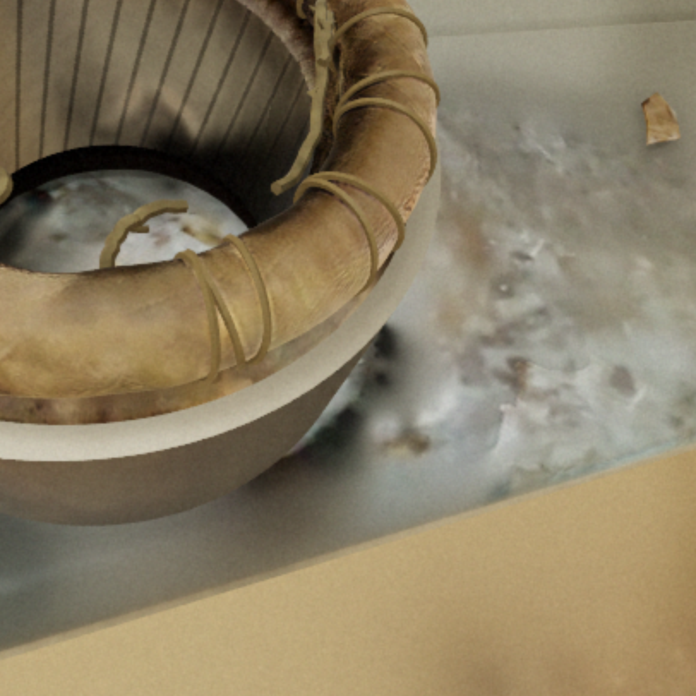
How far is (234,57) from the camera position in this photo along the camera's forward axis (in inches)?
6.09

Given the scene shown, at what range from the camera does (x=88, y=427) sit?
96 mm

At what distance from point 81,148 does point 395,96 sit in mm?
127

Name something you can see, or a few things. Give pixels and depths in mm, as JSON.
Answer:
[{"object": "brown scrap", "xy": [662, 127], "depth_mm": 288}]

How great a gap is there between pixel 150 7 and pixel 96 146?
6.0 cm

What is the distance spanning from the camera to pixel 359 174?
103 mm

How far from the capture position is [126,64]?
16.5 cm

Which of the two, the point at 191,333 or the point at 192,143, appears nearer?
the point at 191,333

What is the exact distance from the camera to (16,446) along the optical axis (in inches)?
3.64

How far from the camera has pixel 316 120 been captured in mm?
112

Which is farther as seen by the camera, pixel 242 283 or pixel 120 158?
pixel 120 158

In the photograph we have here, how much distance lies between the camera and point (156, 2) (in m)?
0.149

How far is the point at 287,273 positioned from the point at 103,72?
0.113 m

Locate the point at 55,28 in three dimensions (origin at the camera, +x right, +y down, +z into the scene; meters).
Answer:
(-0.072, -0.079, 0.150)

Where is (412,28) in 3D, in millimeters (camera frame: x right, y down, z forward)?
(12, -61, 121)

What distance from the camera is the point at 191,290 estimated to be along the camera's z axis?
87 millimetres

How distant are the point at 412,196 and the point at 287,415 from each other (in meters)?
0.044

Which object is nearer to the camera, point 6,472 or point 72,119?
point 6,472
